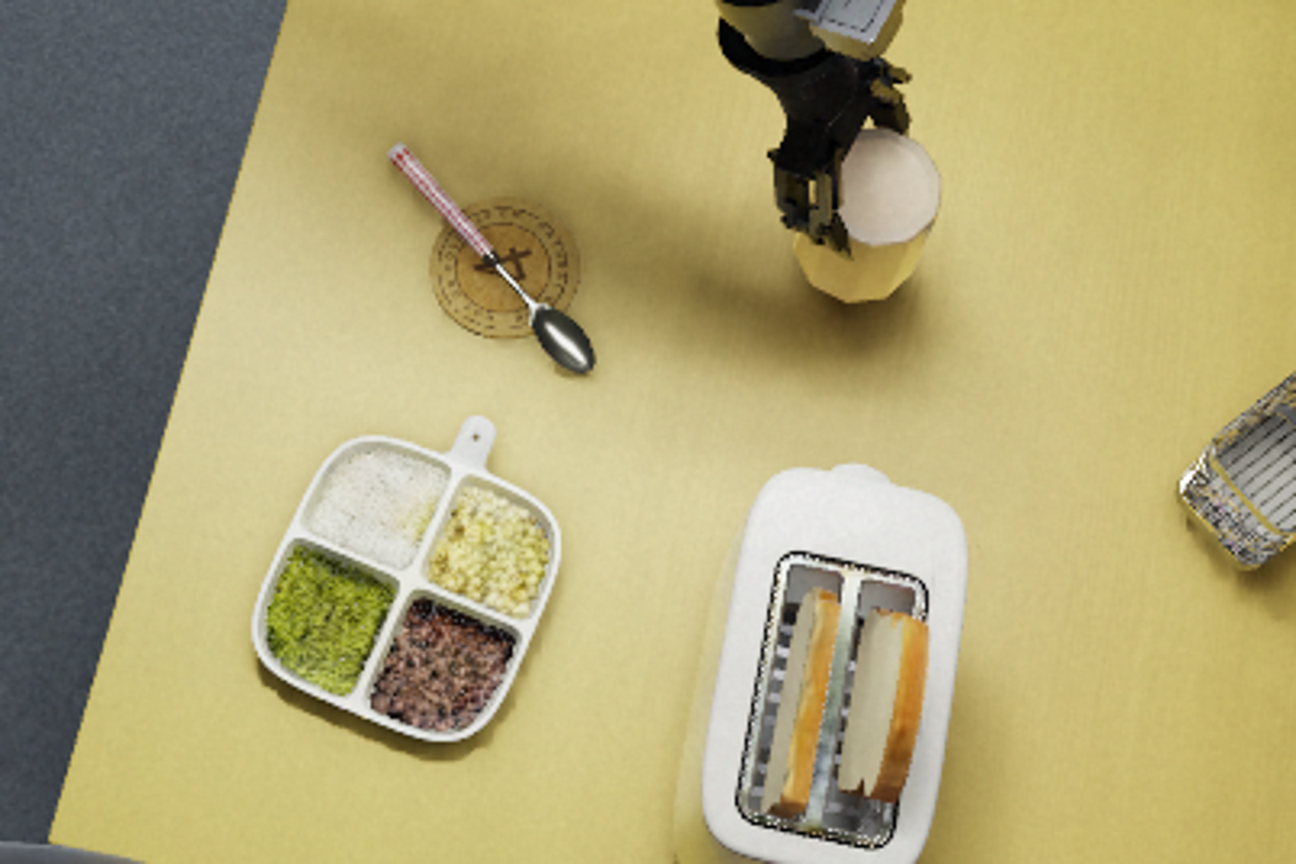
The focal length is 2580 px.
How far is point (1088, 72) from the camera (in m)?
1.784
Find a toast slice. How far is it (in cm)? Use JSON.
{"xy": [797, 746], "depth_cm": 140.6}
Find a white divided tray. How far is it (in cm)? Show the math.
Pixel: (462, 465)
Edges: (353, 712), (480, 416)
Span in pixels = √((480 - 353)² + (712 - 416)²) = 322 px
True span ≈ 20.1 cm
Distance from the camera = focal length × true span / span in pixels = 2580 × 20.1 / 322 = 161.0 cm
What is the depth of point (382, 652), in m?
1.587
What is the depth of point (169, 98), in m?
2.571
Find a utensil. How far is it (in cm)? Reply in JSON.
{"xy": [559, 340], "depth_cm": 168.6}
